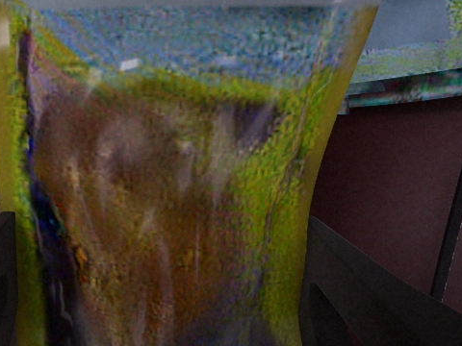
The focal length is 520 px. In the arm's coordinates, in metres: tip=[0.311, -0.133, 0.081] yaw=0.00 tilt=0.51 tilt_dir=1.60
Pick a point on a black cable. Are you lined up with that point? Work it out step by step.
Black cable: pixel (449, 256)
Going straight down, the gripper lands at: (164, 181)
Error right in the picture ≈ 0.097 m
Error up in the picture ≈ -0.017 m
Picture right, in the arm's axes = (cos(yaw), sin(yaw)) = (cos(0.00), sin(0.00)) = (1.000, 0.000)
Picture up, in the arm's axes = (-sin(yaw), cos(yaw)) = (0.000, 1.000)
Move = error right * picture right + error up * picture up = 0.097 * (1.000, 0.000) + (-0.017) * (0.000, 1.000) = (0.097, -0.017) m
Target = tip + move = (0.311, -0.133) + (0.097, -0.017) = (0.408, -0.150) m
Length of the move = sqrt(0.097^2 + (-0.017)^2) = 0.098 m
Lined up (within 0.02 m)? 0.098 >= 0.02, so no
